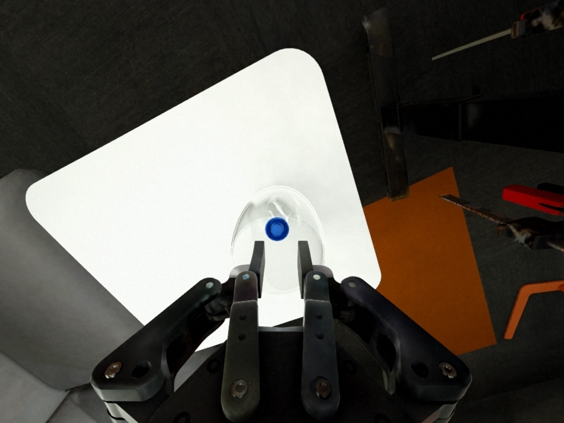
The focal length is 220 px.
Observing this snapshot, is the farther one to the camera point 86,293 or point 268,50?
point 268,50

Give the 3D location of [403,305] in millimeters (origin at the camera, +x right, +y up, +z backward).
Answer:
(661, -509, -1195)

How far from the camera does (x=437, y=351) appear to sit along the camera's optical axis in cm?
8.4

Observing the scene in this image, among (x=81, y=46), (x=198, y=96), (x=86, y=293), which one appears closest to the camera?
(x=198, y=96)

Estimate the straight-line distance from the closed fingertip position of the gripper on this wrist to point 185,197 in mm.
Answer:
182

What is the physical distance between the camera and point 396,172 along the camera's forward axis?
81.6 cm

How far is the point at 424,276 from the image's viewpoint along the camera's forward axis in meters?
1.12

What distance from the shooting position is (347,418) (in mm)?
67

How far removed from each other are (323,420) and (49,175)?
0.39 meters

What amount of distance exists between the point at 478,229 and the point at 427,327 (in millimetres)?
636

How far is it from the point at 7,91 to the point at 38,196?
938 millimetres

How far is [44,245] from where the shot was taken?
1.765ft

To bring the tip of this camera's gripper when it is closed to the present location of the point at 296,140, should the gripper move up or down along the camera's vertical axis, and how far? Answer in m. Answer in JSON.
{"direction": "up", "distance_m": 0.116}

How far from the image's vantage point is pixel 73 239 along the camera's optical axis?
1.034 feet

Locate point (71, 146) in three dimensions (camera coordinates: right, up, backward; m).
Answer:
(-0.830, 0.258, -0.871)

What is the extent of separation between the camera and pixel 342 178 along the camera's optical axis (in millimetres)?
280

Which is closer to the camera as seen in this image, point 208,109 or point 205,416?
point 205,416

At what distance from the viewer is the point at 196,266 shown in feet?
1.09

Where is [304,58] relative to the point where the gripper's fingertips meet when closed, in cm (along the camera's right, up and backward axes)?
(2.4, 19.1, -6.1)

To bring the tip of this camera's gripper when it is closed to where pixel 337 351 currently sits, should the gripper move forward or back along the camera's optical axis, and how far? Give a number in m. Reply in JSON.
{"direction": "back", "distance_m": 0.083}

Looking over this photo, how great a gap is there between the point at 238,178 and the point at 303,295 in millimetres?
184

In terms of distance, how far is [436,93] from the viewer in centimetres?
79.8

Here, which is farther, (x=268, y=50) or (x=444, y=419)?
(x=268, y=50)

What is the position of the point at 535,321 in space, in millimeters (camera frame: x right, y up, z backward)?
(1424, -618, -1241)

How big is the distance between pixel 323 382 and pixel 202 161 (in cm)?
25.8

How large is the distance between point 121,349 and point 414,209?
1102mm

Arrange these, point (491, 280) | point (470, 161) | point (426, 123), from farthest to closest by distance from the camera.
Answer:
point (491, 280) → point (470, 161) → point (426, 123)
